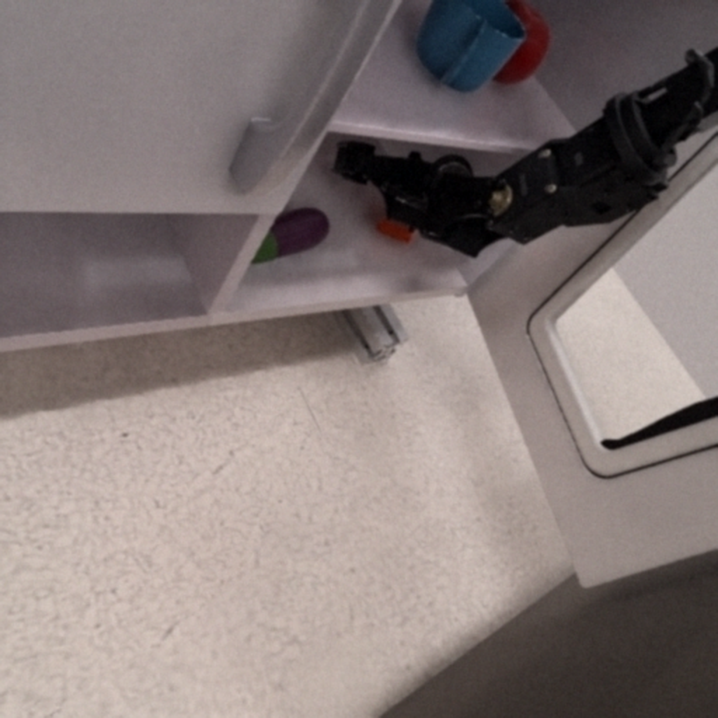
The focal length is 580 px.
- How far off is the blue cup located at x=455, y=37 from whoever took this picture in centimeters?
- 31.2 centimetres
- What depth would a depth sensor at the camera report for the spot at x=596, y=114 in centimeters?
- 39.8 centimetres
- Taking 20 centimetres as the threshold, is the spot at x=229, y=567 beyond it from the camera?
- yes
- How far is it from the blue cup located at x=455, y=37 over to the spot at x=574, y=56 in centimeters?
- 13.9 centimetres
